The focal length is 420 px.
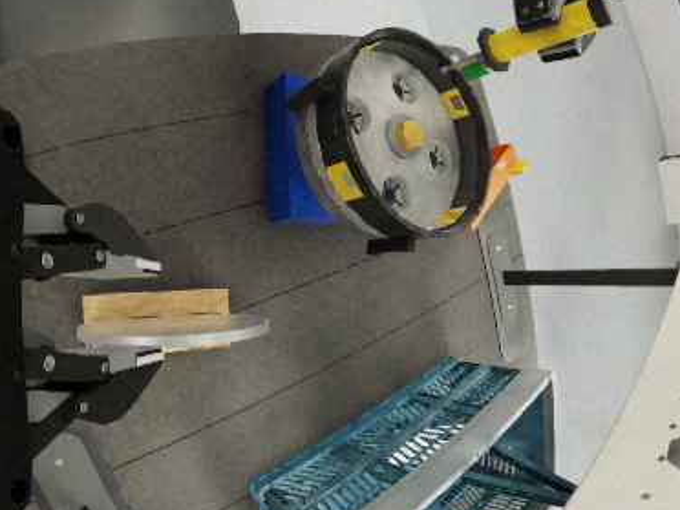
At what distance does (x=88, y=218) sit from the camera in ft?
0.363

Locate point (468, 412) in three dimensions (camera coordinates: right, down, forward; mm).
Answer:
(128, 153, 381)

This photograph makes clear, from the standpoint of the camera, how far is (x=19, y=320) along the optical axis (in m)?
0.065

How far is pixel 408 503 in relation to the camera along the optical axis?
27.0cm

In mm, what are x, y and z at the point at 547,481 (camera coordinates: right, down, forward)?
(162, 171, 264)

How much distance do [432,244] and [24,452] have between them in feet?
1.565

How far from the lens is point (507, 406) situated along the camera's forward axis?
35.9cm

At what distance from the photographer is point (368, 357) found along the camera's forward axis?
0.433m

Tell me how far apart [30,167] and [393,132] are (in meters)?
0.270

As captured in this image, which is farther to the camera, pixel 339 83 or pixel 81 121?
pixel 81 121

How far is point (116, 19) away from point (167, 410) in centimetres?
79.6

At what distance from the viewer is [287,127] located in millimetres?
341

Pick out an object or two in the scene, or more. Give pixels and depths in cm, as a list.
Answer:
- rack (125, 302): 26.7 cm
- round drum (328, 145): 24.6 cm
- disc (205, 333): 20.3 cm
- probe (596, 10): 17.1 cm

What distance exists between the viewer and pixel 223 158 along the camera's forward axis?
348mm

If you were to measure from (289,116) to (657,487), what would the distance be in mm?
362

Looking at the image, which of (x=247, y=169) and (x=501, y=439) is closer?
(x=247, y=169)

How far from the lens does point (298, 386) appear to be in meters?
0.380

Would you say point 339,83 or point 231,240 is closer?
point 339,83
